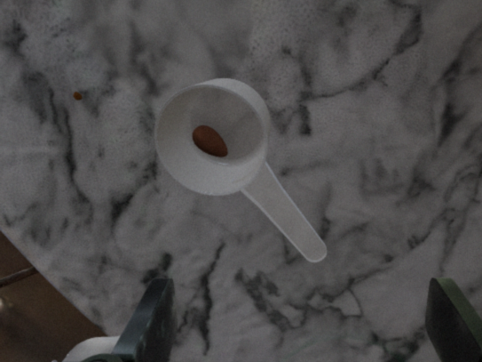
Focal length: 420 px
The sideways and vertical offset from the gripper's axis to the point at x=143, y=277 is 9.0 centimetres to the left and 4.8 centimetres down.
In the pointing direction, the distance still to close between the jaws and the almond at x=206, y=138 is 7.3 centimetres.
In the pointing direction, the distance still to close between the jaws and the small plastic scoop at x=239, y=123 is 8.2 centimetres.
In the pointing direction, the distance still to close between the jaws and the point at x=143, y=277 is 8.1 centimetres.
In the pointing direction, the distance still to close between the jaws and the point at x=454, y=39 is 8.3 centimetres.
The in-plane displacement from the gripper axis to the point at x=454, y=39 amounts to 7.6 centimetres to the right and 8.3 centimetres up.
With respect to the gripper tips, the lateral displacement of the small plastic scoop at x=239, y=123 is 3.0 centimetres to the left.
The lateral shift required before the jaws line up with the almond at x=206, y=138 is 4.6 centimetres to the left.
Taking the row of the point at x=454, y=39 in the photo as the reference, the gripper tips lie below it.
